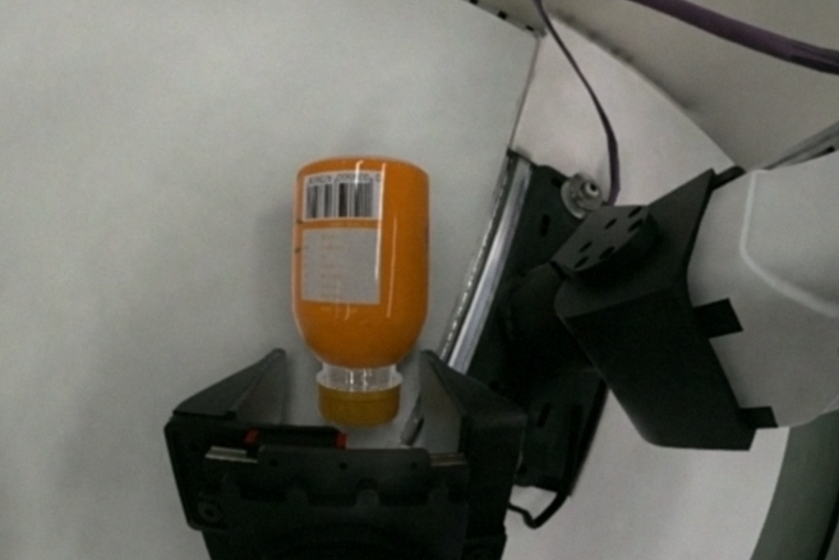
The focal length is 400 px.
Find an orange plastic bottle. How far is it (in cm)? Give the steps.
Position in the image: (355, 260)
Edge pixels: (360, 153), (360, 402)
Size in the image = 402 - 153 = 249 px
Actual size ≈ 10.5 cm
Depth = focal length * actual size / size in the image = 400 * 10.5 / 249 = 16.9 cm
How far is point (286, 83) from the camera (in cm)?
24.3
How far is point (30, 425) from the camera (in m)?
0.170
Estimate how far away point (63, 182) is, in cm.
20.5
